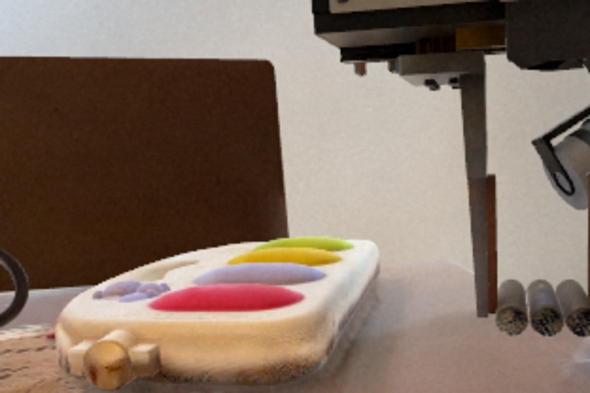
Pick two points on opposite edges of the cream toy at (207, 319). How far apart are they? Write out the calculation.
True size: about 17.6 cm
Edge pixels: (45, 339), (360, 302)
Apparent size = sqrt((360 - 45)^2 + (339 - 302)^2) = 317 px
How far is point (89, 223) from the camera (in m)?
0.70
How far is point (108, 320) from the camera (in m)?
0.31
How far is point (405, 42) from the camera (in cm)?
21.5
